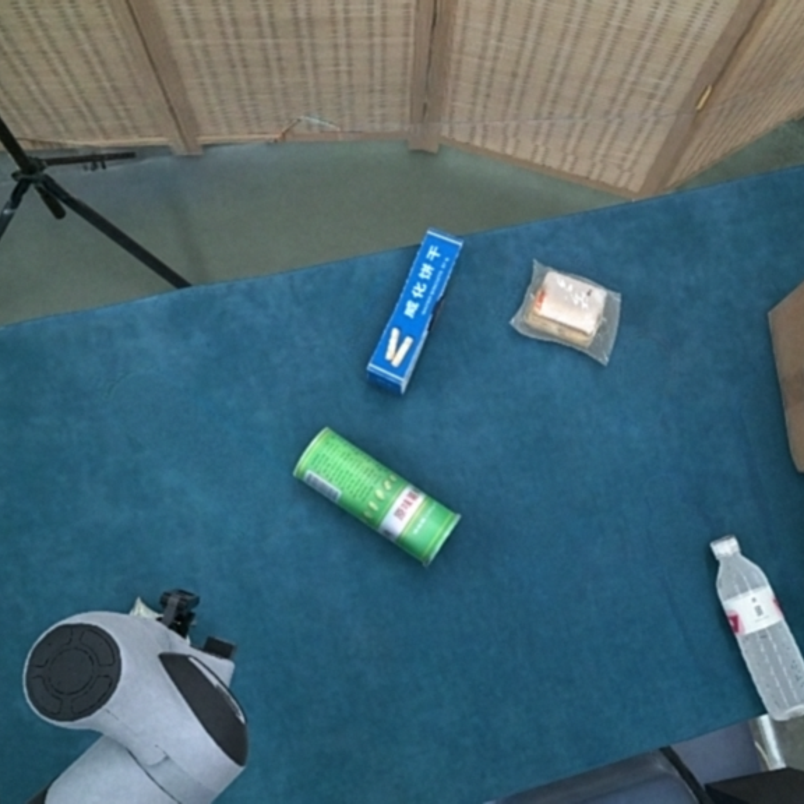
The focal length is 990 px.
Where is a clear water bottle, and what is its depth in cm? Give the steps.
Pixel: (762, 648)
Edge pixels: (729, 555), (798, 716)
Apparent span = sqrt((798 - 729)**2 + (716 - 555)**2) = 175 px
Actual span ~ 20.1 cm
Depth = focal length * actual span / apparent span = 990 * 20.1 / 175 = 113.7 cm
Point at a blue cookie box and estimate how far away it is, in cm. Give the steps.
Pixel: (408, 342)
Edge pixels: (383, 386), (449, 236)
Apparent span = sqrt((449 - 383)**2 + (386 - 236)**2) = 164 px
Actual span ~ 21.1 cm
Depth = focal length * actual span / apparent span = 990 * 21.1 / 164 = 127.4 cm
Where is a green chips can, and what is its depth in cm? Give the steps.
Pixel: (376, 501)
Edge pixels: (307, 448), (439, 538)
Apparent span = sqrt((439 - 307)**2 + (538 - 448)**2) = 160 px
Actual span ~ 18.6 cm
Depth = focal length * actual span / apparent span = 990 * 18.6 / 160 = 115.1 cm
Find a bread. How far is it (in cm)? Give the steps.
Pixel: (575, 304)
Edge pixels: (525, 295), (616, 329)
Apparent span = sqrt((616 - 525)**2 + (329 - 295)**2) = 97 px
Actual span ~ 12.7 cm
Depth = focal length * actual span / apparent span = 990 * 12.7 / 97 = 129.6 cm
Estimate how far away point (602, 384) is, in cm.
129.3
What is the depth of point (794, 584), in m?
1.263
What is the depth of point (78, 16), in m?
1.639
